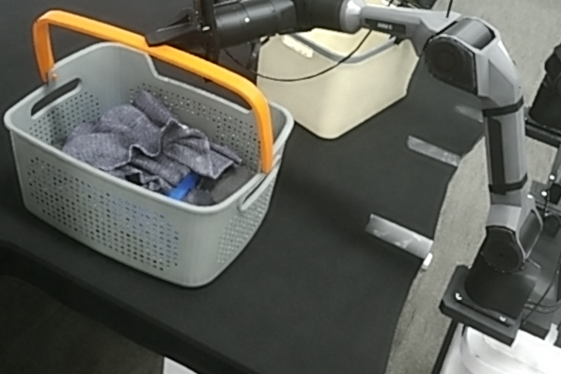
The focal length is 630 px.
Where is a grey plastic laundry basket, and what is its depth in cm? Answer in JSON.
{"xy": [118, 70], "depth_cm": 107.2}
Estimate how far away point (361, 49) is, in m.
1.540
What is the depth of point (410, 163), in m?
1.283
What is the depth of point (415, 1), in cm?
120.3
